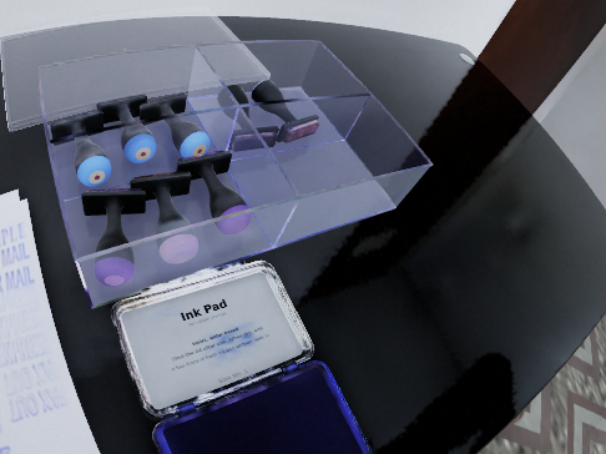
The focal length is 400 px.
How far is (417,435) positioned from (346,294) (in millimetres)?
101

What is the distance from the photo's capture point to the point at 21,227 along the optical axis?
19.4cm

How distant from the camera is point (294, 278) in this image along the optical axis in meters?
0.246

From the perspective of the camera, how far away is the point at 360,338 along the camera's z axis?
23.7 centimetres

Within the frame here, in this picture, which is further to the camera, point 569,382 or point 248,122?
point 569,382

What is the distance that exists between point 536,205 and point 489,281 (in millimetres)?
174

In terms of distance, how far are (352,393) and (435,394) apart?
6.1cm

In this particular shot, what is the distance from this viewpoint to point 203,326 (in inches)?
8.15

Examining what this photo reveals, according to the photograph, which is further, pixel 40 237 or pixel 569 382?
pixel 569 382

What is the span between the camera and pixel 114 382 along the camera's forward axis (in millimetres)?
173

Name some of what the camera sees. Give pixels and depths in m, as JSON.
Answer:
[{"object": "stamp", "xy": [129, 202], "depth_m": 0.220}]

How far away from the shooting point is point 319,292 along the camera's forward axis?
24.7cm

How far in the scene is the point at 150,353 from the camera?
0.188 metres

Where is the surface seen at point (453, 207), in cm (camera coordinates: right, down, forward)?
(13.7, -1.9, 34.6)

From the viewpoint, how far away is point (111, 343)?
0.184 meters

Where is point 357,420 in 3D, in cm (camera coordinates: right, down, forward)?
(3.2, 10.9, 20.5)

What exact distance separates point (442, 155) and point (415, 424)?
0.272 meters

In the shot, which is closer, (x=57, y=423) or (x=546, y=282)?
(x=57, y=423)
